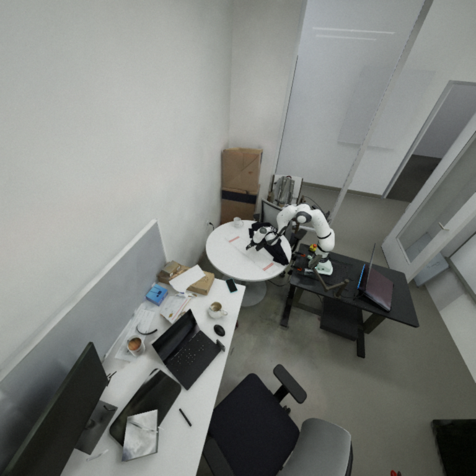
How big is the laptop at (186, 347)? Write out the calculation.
Actual size ≈ 35.2 cm
Opposite edges: (169, 327), (205, 369)
Apparent size = √((205 − 169)² + (369 − 327)²) = 55 px
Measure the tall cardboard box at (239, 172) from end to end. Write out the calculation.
Actual size ≈ 59.1 cm
Opposite edges: (237, 189), (243, 147)
Apparent size = √((243 − 237)² + (189 − 147)²) = 42 px
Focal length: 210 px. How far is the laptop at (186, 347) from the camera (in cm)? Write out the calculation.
Distance from the camera = focal length × actual size ÷ apparent size = 210 × 35.2 ÷ 55 = 134.4 cm
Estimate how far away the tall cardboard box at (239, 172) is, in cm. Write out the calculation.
Distance from the camera = focal length × actual size ÷ apparent size = 210 × 59.1 ÷ 42 = 295.5 cm
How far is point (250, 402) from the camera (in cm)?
144.4
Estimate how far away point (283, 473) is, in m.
1.070
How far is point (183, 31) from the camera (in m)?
1.465
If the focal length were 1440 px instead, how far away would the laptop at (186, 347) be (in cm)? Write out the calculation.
Distance from the camera = focal length × actual size ÷ apparent size = 1440 × 35.2 ÷ 55 = 921.6 cm
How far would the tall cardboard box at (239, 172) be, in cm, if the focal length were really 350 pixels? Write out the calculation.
Distance from the camera = focal length × actual size ÷ apparent size = 350 × 59.1 ÷ 42 = 492.5 cm
